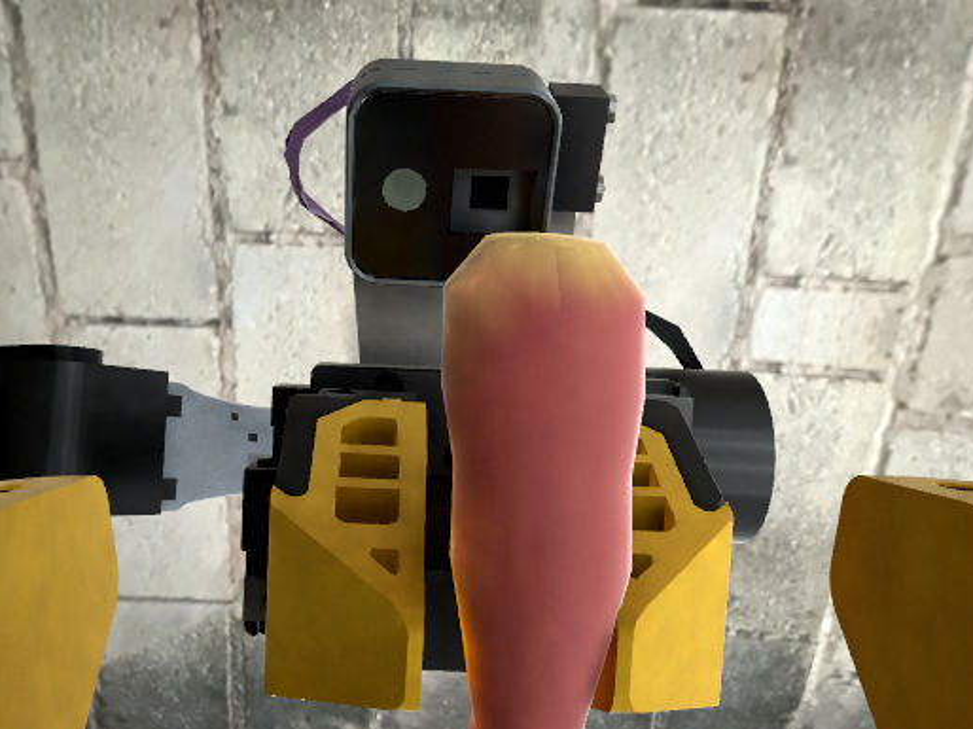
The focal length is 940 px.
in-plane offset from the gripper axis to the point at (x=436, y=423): left 0.2 cm / down 3.8 cm
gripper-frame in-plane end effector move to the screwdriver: right 1.0 cm / up 0.1 cm
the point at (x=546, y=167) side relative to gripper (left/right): right
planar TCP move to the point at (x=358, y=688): left 1.5 cm / down 4.5 cm
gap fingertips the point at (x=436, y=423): 10.8 cm
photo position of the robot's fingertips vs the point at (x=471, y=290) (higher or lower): lower
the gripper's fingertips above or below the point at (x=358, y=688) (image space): above
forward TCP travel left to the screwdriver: 2.1 cm
